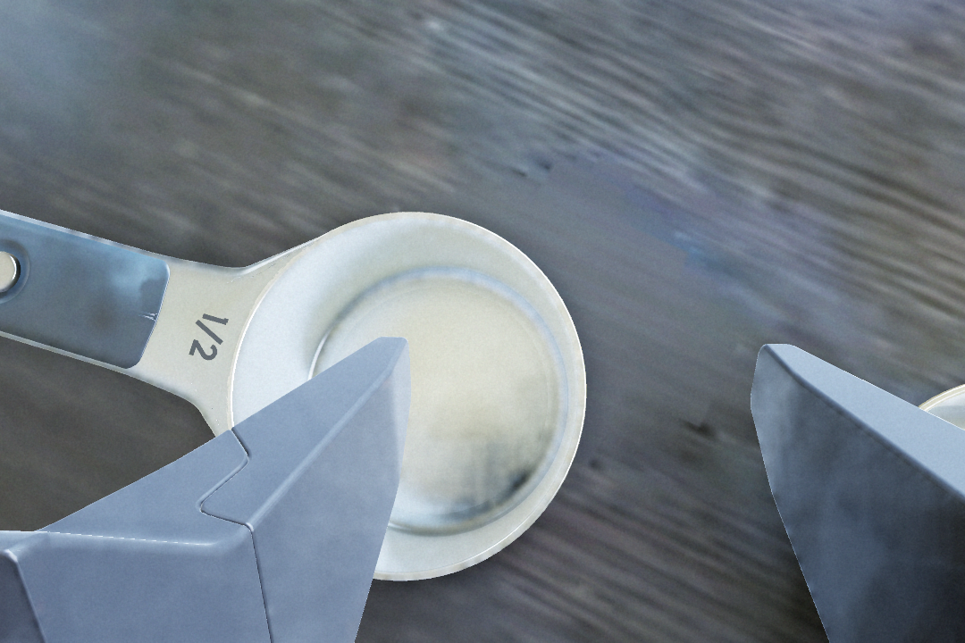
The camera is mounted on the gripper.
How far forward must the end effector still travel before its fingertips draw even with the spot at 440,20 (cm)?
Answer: 11.9 cm
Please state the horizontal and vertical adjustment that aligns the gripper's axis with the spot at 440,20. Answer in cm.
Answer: Left: 3.0 cm, up: 3.8 cm
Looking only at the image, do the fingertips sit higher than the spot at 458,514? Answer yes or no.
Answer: Yes
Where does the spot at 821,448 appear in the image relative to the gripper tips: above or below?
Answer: Below
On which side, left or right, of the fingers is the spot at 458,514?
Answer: Left
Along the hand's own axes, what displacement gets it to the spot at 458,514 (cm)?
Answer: Left: 2.4 cm, down: 6.5 cm, forward: 4.5 cm
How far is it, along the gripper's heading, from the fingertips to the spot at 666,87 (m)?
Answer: 0.104 m
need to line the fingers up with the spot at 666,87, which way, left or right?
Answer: Right
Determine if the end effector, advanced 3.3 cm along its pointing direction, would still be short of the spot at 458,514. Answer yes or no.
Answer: Yes
